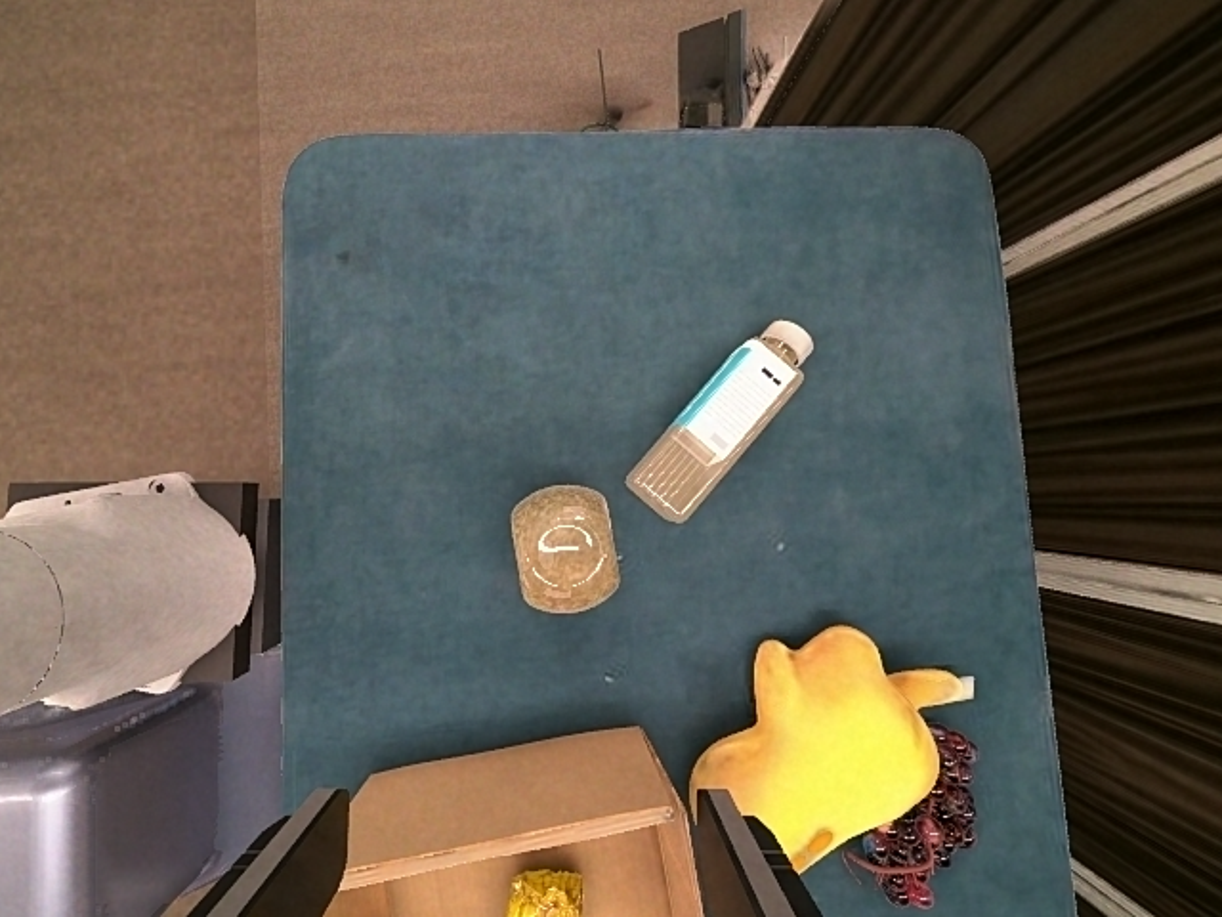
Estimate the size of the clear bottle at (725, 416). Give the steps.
Actual size ~ 18.7 cm
Edges: (649, 506), (787, 343)
Size in pixels = sqrt((787 - 649)**2 + (506 - 343)**2) = 214 px
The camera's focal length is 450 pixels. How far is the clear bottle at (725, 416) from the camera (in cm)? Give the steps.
Distance = focal length * actual size / size in pixels = 450 * 18.7 / 214 = 39.3 cm
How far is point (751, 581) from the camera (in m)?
0.422
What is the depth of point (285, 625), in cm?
41.2
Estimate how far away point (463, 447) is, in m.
0.427
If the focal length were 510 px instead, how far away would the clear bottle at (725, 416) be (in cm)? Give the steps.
Distance = focal length * actual size / size in pixels = 510 * 18.7 / 214 = 44.6 cm
